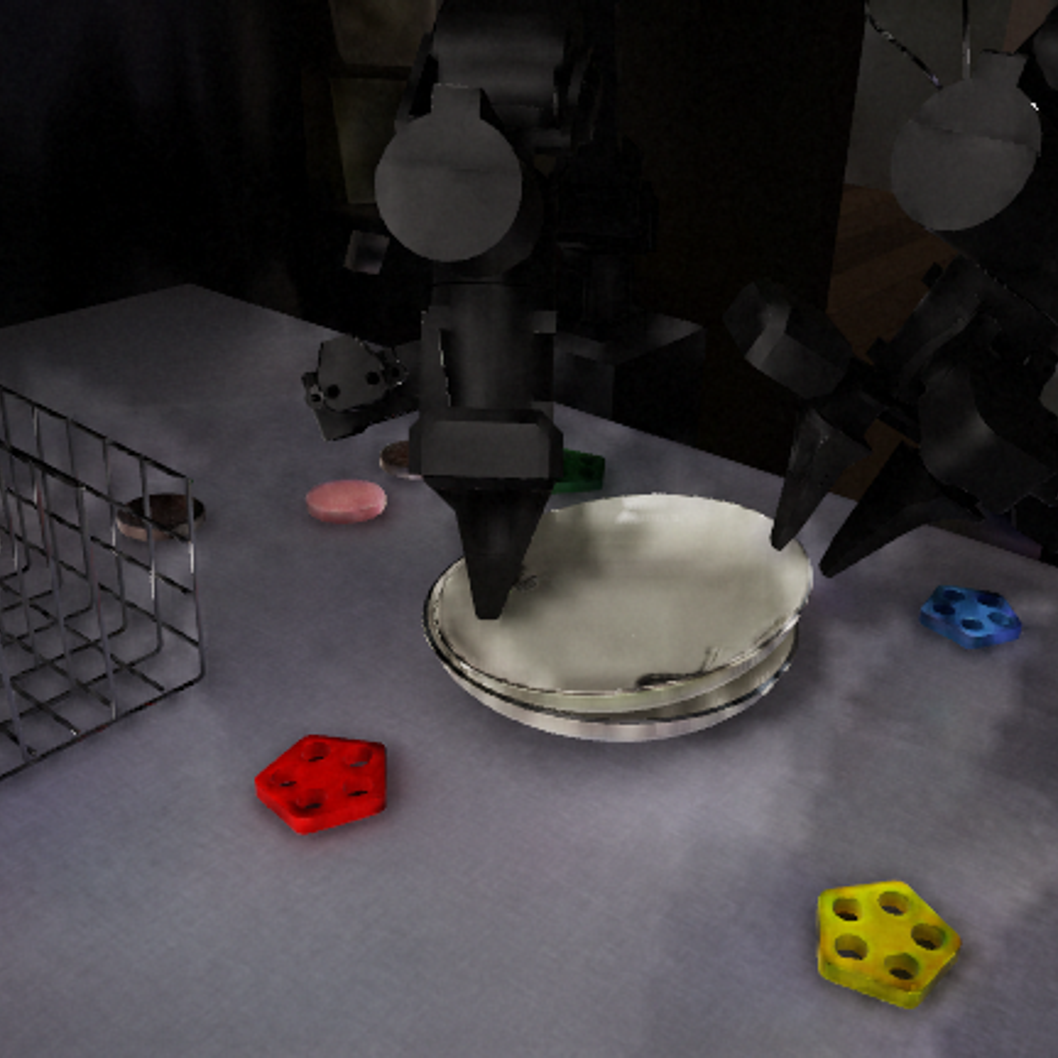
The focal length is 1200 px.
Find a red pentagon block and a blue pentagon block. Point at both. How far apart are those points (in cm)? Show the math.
Red pentagon block: at (344, 777), depth ≈ 49.0 cm
Blue pentagon block: at (978, 623), depth ≈ 63.7 cm
Difference in the image plane ≈ 29.9 cm
Depth difference = 63.7 − 49.0 = 14.7 cm
Distance = √(difference in the image plane² + depth difference²) = √(29.9² + 14.7²) = 33.3 cm
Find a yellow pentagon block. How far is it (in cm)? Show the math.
Pixel: (895, 949)
Edges: (815, 913), (955, 964)
Span in pixels = √((955 − 815)² + (964 − 913)²) = 149 px
Physical span ≈ 5.2 cm
Depth = focal length × physical span / span in pixels = 1200 × 5.2 / 149 = 41.9 cm
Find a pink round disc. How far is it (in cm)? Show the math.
Pixel: (351, 510)
Edges: (306, 502), (384, 502)
Span in pixels = 384 − 306 = 78 px
Physical span ≈ 4.4 cm
Depth = focal length × physical span / span in pixels = 1200 × 4.4 / 78 = 67.7 cm
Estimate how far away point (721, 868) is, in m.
0.471
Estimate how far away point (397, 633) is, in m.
0.600
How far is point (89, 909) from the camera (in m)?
0.430
